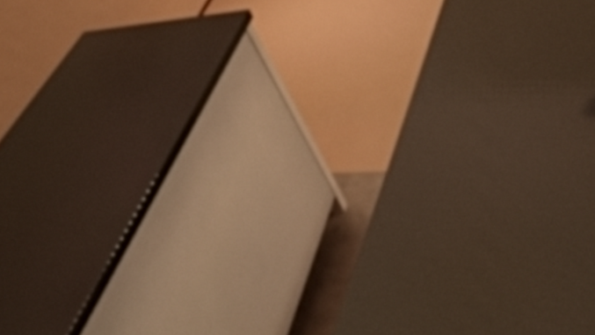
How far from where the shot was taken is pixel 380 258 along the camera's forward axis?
1.46 m

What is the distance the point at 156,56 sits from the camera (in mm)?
2189

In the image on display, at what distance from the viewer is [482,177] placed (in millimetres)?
1500

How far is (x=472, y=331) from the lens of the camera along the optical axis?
126.9 cm

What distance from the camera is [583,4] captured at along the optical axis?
174.6 centimetres

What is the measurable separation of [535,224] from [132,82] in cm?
126.7

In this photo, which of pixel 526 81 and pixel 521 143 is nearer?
pixel 521 143

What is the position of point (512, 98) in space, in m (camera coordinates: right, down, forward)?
(0.497, -0.160, 1.622)

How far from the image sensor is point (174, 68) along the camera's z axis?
6.903 ft

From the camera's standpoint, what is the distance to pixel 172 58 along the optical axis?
2145 millimetres

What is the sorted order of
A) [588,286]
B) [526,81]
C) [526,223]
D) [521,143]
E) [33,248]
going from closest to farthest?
[588,286] → [526,223] → [521,143] → [526,81] → [33,248]

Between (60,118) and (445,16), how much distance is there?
1140mm

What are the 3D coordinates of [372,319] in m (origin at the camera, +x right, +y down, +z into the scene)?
(0.143, 0.289, 1.371)

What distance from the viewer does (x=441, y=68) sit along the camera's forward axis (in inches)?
70.50

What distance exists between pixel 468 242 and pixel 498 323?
0.19 meters

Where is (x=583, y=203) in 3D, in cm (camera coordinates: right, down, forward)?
(55.3, 7.0, 135.6)

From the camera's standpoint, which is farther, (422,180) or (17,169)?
(17,169)

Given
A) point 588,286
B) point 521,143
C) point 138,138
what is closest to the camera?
point 588,286

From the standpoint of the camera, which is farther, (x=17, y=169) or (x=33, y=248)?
(x=17, y=169)

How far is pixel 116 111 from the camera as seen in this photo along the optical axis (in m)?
2.06

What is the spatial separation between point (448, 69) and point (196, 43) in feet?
2.56

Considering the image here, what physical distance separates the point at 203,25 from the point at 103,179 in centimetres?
61.2

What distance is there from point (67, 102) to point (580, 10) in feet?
4.83
